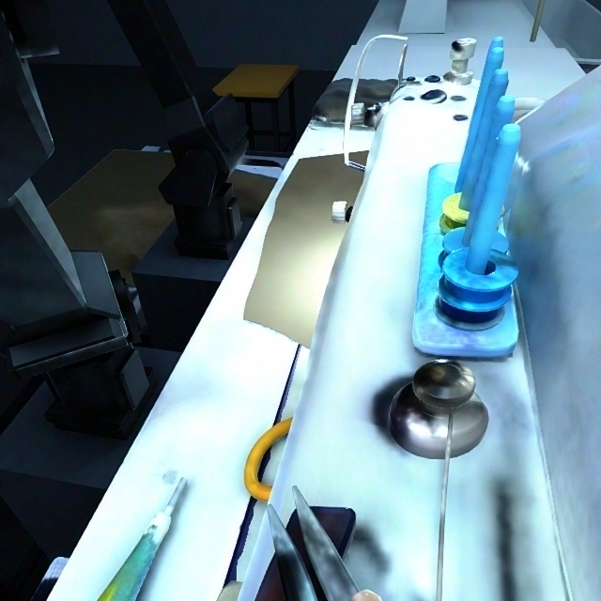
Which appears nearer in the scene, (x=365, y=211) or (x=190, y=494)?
(x=365, y=211)

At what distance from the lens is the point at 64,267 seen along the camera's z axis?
217mm

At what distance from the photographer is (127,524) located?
1.098 ft

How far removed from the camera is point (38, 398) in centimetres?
42.5

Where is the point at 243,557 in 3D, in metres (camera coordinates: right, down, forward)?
(-0.036, 0.162, 0.315)

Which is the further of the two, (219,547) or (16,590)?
(16,590)

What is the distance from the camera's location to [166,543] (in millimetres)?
324

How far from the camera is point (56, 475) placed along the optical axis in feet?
1.21

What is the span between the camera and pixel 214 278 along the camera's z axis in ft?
1.81

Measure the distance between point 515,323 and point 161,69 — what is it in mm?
430

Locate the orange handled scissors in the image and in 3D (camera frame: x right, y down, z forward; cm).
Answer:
(253, 485), at (-3.2, 12.6, 34.1)

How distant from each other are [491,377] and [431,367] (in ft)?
0.09

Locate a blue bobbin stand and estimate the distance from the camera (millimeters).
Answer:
(477, 161), 179 millimeters

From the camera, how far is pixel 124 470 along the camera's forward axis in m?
0.37

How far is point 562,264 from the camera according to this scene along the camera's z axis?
129 millimetres

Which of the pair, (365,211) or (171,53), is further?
(171,53)

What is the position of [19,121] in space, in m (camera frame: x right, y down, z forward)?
(-0.054, -0.035, 0.097)

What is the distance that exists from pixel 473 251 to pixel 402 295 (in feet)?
0.13

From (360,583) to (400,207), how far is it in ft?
0.53
